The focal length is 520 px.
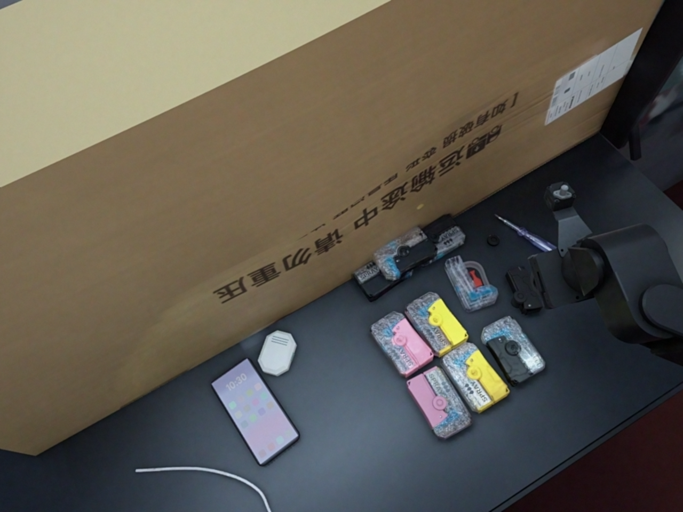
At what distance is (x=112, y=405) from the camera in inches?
30.47

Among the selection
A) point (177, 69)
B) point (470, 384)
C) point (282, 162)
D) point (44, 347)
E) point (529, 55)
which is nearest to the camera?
point (177, 69)

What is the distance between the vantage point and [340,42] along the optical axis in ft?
1.490

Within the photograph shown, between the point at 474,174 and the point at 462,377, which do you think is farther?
the point at 474,174

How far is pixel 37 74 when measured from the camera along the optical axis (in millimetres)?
447

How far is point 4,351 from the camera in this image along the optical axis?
1.806ft

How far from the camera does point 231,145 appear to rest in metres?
0.479

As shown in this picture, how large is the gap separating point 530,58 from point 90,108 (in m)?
0.508

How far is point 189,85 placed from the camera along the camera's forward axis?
425 mm

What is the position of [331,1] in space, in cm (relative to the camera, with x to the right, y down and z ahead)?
(-0.9, -22.2, 45.6)

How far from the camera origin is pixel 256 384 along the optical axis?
0.787m

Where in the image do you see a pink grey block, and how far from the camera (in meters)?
[390, 327], 0.794 meters

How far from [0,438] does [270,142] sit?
1.790ft

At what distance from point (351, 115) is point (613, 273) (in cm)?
29.9

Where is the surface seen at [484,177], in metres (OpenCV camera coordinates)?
(0.230, -0.127, 0.843)

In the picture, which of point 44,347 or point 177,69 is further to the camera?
point 44,347

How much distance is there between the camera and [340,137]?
55.5 centimetres

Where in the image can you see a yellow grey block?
(463, 368)

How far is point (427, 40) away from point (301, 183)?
195mm
